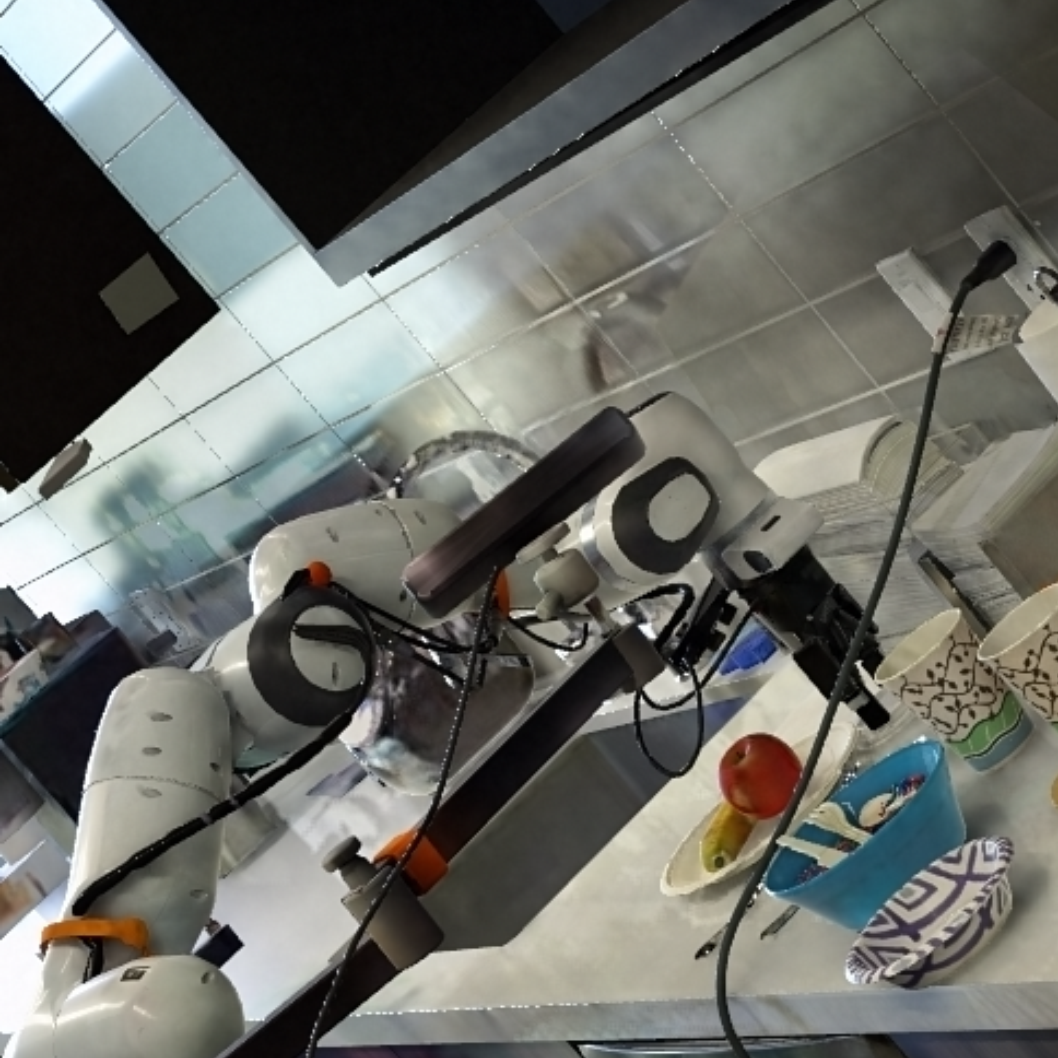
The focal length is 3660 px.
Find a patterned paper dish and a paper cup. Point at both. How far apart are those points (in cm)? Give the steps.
Patterned paper dish: pixel (941, 899), depth ≈ 267.2 cm
Paper cup: pixel (1048, 672), depth ≈ 271.6 cm
Offset across the image ≈ 18.4 cm
Depth offset = 271.6 - 267.2 = 4.4 cm
Total distance = √(offset across the image² + depth offset²) = √(18.4² + 4.4²) = 18.9 cm
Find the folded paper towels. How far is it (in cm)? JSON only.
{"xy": [823, 460], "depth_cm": 332.2}
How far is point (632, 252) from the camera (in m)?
3.539
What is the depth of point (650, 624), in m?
3.882
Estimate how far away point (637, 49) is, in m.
2.535
